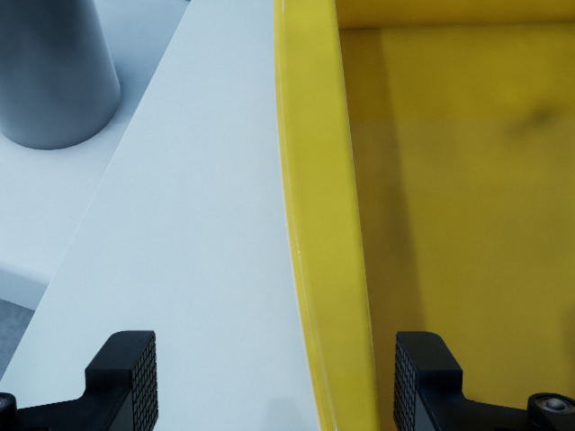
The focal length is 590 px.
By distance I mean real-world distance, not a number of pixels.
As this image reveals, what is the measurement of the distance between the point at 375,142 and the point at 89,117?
605mm

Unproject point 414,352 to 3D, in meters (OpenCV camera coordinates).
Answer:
(0.022, 0.024, 0.103)

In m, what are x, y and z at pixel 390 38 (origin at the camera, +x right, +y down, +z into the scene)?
(0.040, -0.069, 0.229)

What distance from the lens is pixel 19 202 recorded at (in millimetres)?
721

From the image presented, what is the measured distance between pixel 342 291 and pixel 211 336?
0.081 metres

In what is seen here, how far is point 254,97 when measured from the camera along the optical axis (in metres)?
0.223

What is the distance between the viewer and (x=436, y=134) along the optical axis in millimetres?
211

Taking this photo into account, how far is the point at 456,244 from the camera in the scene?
193 mm

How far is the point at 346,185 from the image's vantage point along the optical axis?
0.406 ft

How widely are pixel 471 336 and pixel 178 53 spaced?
0.151m

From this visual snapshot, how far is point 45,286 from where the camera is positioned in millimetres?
697

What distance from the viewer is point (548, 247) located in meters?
0.192

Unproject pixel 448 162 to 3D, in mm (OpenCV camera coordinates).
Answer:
(56, -19, 206)

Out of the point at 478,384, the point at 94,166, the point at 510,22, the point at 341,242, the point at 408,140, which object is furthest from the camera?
the point at 94,166

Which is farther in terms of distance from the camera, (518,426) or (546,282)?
(546,282)

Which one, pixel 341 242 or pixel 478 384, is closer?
pixel 341 242

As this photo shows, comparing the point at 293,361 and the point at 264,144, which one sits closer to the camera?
the point at 293,361

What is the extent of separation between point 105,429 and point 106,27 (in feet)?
2.823

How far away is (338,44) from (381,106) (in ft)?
0.255

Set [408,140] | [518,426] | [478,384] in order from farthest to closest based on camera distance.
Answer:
1. [408,140]
2. [478,384]
3. [518,426]

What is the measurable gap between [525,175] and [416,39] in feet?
0.225

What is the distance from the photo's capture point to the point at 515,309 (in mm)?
183

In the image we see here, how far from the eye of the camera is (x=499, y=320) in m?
0.182
